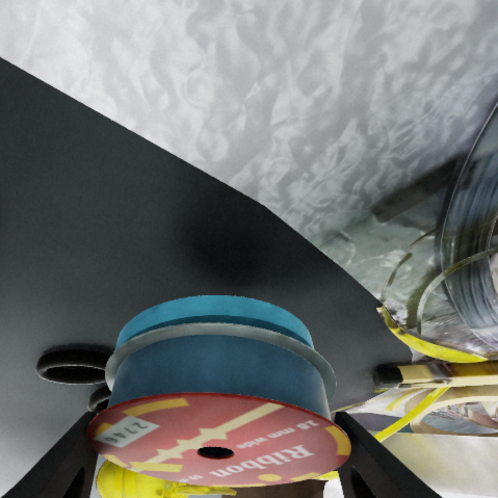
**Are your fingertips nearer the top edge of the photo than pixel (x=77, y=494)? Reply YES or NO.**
YES

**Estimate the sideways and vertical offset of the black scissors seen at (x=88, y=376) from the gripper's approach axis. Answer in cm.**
8 centimeters left, then 6 centimeters down

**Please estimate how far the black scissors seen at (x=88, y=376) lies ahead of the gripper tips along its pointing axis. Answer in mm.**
84 millimeters

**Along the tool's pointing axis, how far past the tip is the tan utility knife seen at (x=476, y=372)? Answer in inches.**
3 inches

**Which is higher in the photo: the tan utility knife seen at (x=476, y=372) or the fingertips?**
the tan utility knife seen at (x=476, y=372)

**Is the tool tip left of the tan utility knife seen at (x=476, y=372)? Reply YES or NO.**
YES

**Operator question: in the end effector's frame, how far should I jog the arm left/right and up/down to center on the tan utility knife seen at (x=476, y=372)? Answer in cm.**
17 centimeters right, then 6 centimeters down

